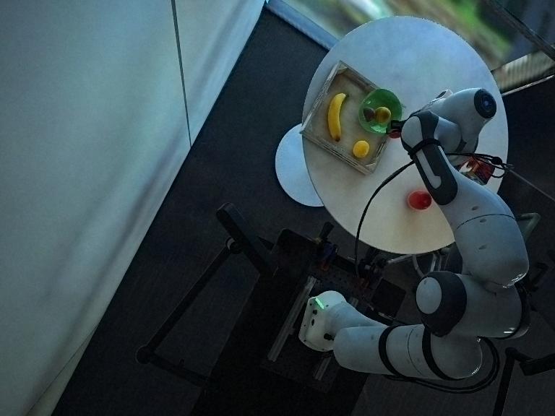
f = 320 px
Tell me how far into the scene the yellow banana at (335, 113) sits, measured from the camera. I need it in mm.
=> about 1111 mm
Q: distance between the red apple at (417, 202) and the yellow banana at (335, 113) (mm)?
=> about 444 mm
Distance of the spot at (478, 87) from the lens (mm)?
=> about 1309 mm
